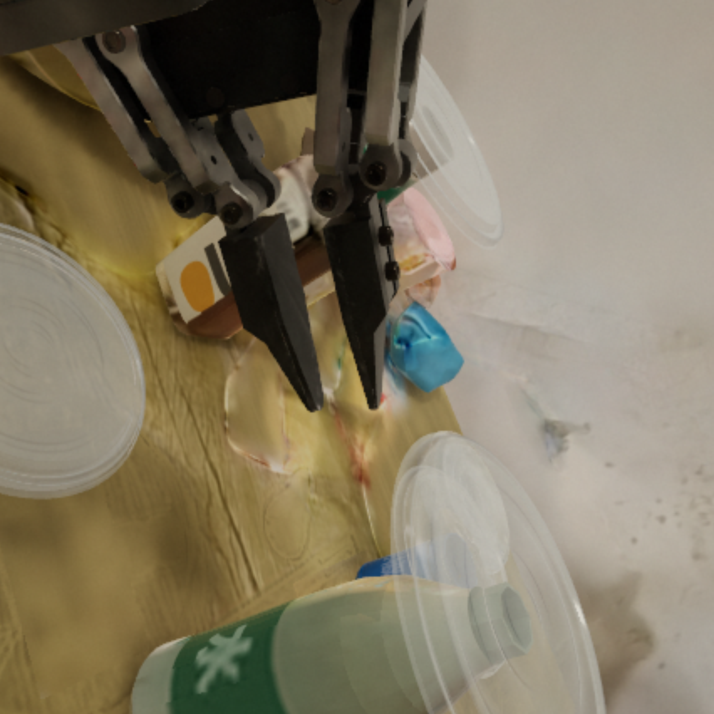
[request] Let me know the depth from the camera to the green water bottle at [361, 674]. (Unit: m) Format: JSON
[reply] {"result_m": 0.247}
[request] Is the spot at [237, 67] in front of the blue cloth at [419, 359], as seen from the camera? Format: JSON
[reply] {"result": true}
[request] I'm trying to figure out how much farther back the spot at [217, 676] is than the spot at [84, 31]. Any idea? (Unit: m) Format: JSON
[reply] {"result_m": 0.175}
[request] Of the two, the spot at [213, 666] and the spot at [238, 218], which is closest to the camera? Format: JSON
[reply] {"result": "spot at [238, 218]"}
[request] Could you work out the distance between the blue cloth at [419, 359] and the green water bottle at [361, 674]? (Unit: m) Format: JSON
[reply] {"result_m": 0.438}
